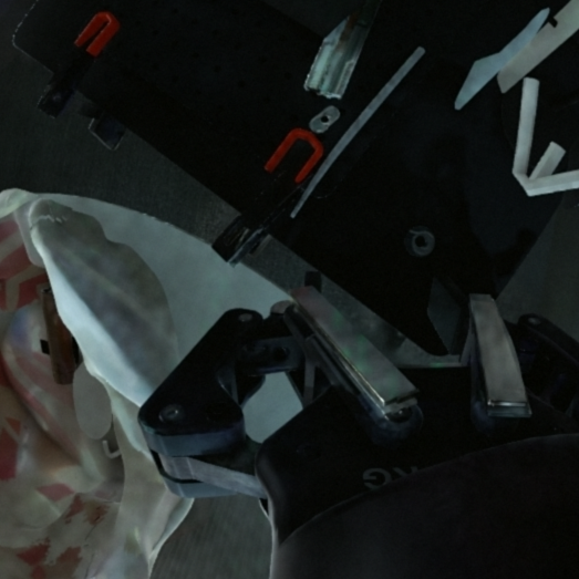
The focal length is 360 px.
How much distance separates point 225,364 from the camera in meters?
0.094

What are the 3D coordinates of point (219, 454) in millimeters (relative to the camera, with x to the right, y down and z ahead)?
(-16, 38, 74)

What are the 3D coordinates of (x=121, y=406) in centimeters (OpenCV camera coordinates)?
(-8.9, 6.2, 16.7)

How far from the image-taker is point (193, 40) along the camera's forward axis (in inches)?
9.04

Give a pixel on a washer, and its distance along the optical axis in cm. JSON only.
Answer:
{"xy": [416, 231], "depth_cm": 26.4}

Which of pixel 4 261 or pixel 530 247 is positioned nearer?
pixel 4 261

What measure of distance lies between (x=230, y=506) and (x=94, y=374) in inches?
8.81

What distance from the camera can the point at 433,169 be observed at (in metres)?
0.255

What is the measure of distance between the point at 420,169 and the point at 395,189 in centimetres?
2.6

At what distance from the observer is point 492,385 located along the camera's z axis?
0.227ft

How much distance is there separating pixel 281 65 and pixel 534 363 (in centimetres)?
25.0

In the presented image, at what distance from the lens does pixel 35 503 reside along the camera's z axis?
9.91 inches

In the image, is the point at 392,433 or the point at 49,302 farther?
the point at 49,302

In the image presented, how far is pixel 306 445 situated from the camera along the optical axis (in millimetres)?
70

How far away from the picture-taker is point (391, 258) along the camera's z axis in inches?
10.68

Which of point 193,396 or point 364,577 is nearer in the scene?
point 364,577

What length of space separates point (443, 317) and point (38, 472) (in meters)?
0.415

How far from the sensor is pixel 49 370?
31.8cm
